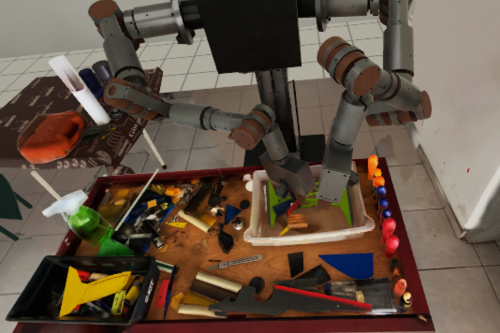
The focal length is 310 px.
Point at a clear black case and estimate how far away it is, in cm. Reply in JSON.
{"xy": [382, 298], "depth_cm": 72.2}
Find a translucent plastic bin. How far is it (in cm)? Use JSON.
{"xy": [258, 233], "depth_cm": 90.3}
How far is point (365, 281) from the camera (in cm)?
75.4
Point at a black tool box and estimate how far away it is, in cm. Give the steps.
Pixel: (45, 283)
Edges: (24, 288), (154, 291)
Apparent size = √((154 - 24)² + (291 - 288)²) = 130 px
True size ≈ 32.7 cm
Distance = focal length × true size / apparent size = 310 × 32.7 / 130 = 78.0 cm
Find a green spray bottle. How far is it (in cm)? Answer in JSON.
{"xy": [91, 234], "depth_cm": 88.5}
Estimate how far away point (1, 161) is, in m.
1.414
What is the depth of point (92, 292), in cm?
79.8
